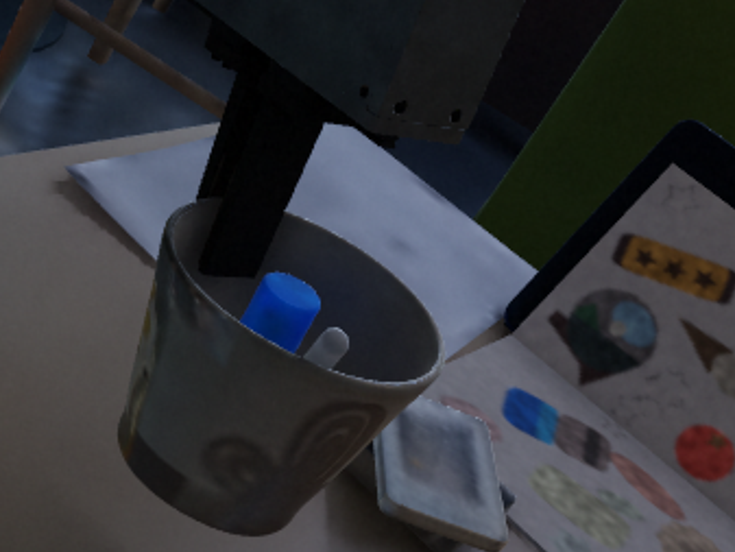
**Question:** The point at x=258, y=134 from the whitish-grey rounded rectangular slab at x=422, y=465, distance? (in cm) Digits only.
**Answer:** 23.4

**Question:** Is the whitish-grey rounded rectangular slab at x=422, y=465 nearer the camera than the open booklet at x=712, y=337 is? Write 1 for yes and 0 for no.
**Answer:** 1

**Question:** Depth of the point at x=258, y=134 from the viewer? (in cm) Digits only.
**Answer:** 55.4

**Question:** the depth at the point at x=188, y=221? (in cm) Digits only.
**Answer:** 56.2

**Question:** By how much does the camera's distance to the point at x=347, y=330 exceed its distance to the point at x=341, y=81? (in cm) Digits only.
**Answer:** 9.3

